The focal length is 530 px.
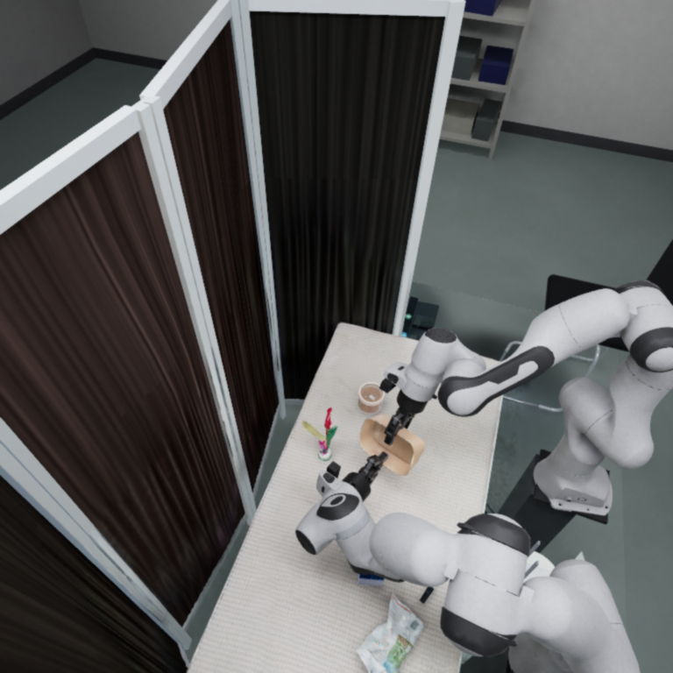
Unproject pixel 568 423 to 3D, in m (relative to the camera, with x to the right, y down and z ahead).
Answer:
(0.598, 0.225, 1.360)

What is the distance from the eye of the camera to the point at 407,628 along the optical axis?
4.242 ft

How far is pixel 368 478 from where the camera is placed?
1.359m

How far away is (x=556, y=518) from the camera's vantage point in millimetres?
1594

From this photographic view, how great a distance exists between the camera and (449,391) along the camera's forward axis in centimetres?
114.7

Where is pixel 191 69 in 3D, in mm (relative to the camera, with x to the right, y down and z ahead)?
(-269, -496, 980)

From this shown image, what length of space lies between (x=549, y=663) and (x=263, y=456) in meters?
1.359

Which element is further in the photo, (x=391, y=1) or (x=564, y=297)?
(x=564, y=297)

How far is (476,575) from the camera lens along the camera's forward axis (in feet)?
2.728

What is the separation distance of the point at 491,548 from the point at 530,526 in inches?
37.75

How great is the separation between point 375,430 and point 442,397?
34.8cm

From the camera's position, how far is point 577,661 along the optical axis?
2.988 ft

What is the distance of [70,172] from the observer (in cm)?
73.4

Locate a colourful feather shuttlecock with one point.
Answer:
(324, 455)

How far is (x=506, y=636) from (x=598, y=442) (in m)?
0.636

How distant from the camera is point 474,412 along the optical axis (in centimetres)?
115.7

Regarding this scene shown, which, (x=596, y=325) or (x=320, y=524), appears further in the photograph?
(x=320, y=524)

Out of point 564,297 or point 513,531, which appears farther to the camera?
point 564,297
